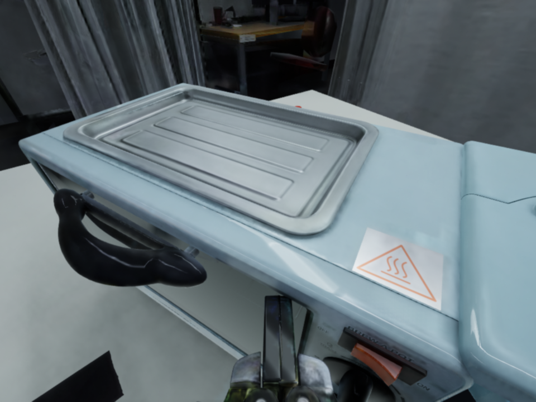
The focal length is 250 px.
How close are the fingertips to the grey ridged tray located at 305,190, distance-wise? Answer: About 7.6 cm
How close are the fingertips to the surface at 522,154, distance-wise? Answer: About 20.1 cm
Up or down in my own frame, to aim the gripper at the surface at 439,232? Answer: Up
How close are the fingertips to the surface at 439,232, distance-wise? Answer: About 9.1 cm
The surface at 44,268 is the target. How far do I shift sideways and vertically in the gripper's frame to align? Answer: Left by 31.4 cm / down by 14.4 cm
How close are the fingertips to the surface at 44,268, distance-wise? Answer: About 38.7 cm
